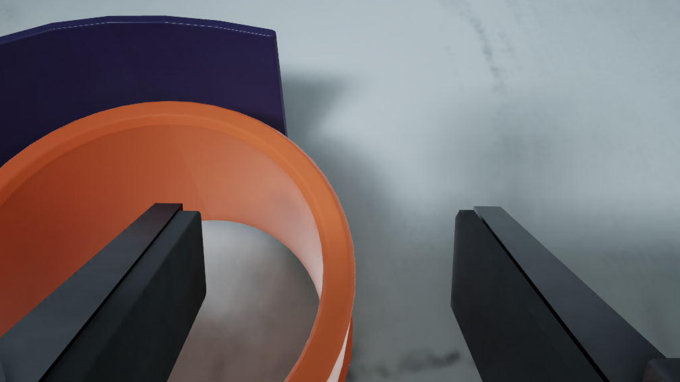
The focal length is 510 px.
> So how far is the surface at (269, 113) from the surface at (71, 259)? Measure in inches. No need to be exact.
2
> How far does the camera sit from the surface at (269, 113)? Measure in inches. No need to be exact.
5
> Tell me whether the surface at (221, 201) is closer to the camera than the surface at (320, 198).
nope
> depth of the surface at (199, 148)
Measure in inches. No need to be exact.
4
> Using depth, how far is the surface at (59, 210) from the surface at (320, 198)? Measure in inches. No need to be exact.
2
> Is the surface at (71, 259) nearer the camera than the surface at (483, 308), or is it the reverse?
surface at (483, 308)
